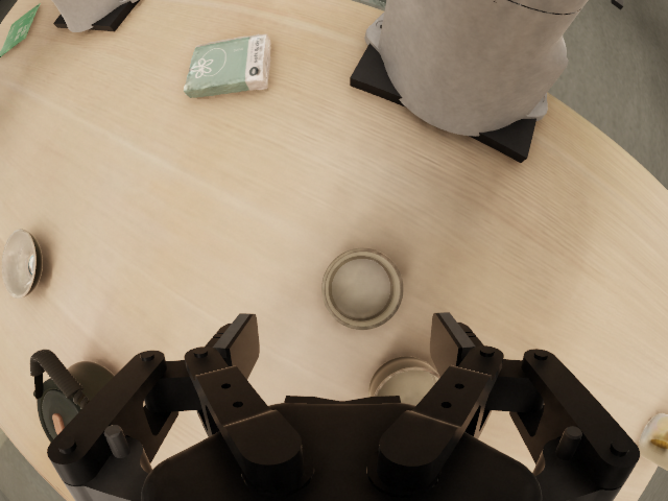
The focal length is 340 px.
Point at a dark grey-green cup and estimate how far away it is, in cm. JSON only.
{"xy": [358, 289], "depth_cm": 25.9}
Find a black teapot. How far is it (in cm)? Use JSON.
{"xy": [85, 383], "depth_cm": 21.6}
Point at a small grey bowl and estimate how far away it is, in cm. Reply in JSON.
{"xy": [27, 260], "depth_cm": 27.5}
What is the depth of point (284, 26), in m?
0.29
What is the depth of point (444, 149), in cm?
27.1
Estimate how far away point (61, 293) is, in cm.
27.5
